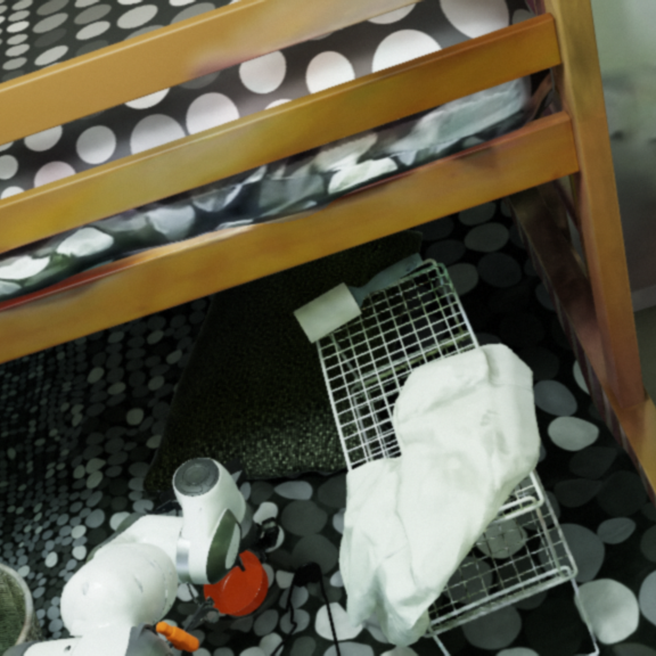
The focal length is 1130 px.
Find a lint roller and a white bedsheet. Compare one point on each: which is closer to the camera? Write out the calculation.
Lint roller: at (343, 298), depth ≈ 187.7 cm
White bedsheet: at (482, 418), depth ≈ 158.4 cm
Compare the depths: 158.4 < 187.7
Closer: white bedsheet
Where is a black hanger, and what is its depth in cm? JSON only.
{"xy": [304, 577], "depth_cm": 197.7}
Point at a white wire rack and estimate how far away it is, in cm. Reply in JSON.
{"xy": [456, 624], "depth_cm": 166.2}
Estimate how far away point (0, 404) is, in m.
2.557
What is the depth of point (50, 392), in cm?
253.5
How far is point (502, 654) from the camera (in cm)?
177.4
